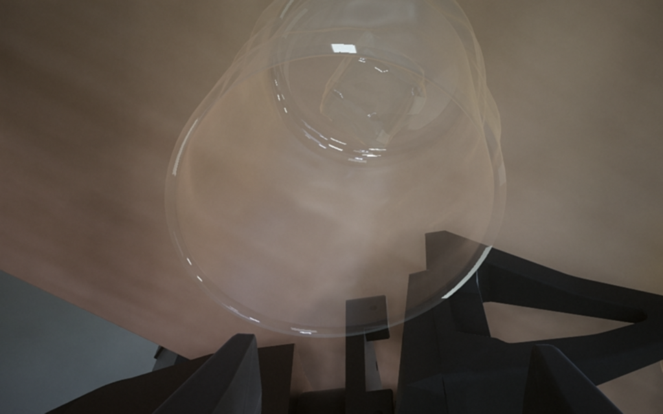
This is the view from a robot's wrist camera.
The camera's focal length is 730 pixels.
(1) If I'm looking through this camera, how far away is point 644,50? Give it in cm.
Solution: 21.5
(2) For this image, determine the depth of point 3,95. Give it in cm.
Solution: 24.2
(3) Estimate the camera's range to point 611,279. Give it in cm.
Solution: 25.8
